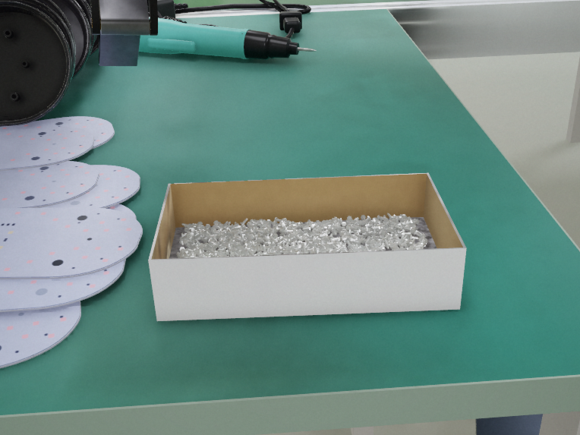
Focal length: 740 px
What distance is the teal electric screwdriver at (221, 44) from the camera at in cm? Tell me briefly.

About 87.0 cm.

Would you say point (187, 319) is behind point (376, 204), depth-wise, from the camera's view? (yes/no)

no

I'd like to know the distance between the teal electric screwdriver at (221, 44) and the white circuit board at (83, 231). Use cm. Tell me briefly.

Around 41.8 cm.

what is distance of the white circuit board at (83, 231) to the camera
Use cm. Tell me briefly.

Around 51.7 cm.

